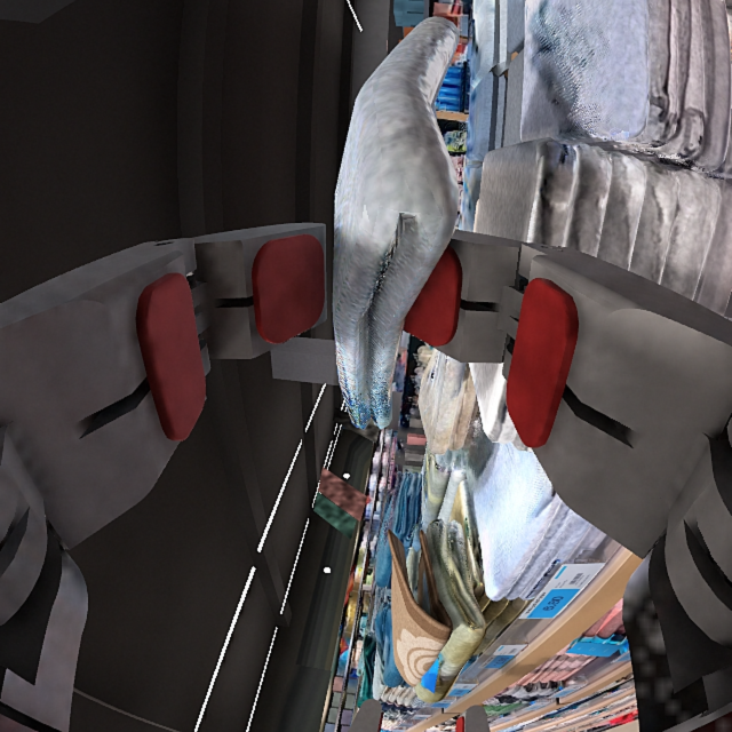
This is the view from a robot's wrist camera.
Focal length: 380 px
Between the tan towel located at (411, 621) and the spot at (180, 276), the greater distance from the camera belongs to the tan towel located at (411, 621).
The direct distance between the spot at (301, 254) and the tan towel located at (411, 621) works out to 32.8 centimetres.
Looking through the camera, the spot at (301, 254) is about 10.8 centimetres away.
Taking depth into account, the spot at (530, 224) and the spot at (180, 276) are 14.7 centimetres apart.
In this image, the depth of the spot at (542, 364) is roughly 6.1 centimetres.
From the camera, the spot at (530, 224) is more distant than the spot at (684, 478) by 11.3 centimetres.
Comparing how far the spot at (49, 535) and the spot at (434, 22) are from the camera, the farther is the spot at (434, 22).
